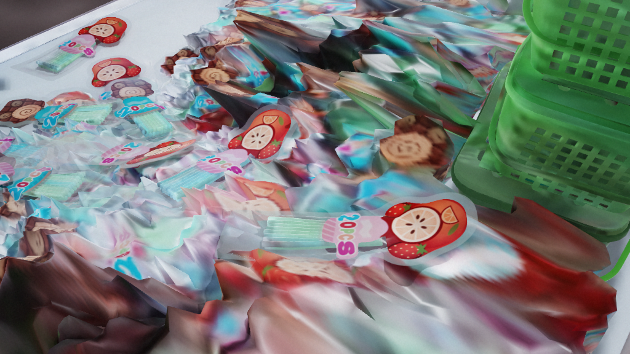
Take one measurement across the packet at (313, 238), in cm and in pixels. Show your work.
True size ~ 16.6 cm
Opposite edges: (216, 246), (477, 225)
Size in the image = sqrt((477 - 216)**2 + (246 - 225)**2) = 262 px
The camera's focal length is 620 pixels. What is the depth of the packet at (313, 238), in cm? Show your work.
Depth = focal length * true size / size in the image = 620 * 16.6 / 262 = 39.3 cm
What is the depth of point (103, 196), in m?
0.510
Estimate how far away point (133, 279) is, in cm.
40.5
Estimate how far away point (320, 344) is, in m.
0.351
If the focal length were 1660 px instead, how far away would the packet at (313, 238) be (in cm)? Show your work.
Depth = focal length * true size / size in the image = 1660 * 16.6 / 262 = 105.2 cm
